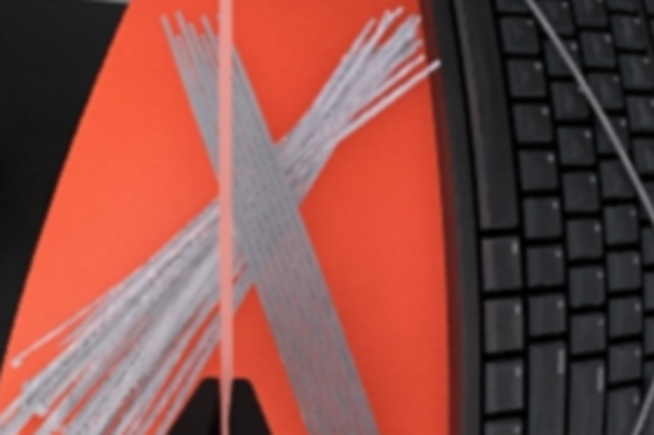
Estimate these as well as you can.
<question>Is the black keyboard at (594, 299) positioned to the left or right of the gripper in this frame?</question>
<answer>right</answer>
<question>What distance along the pointing axis separates the jaws from the black keyboard at (594, 299)? Roughly is fine.</question>
<answer>8 cm</answer>
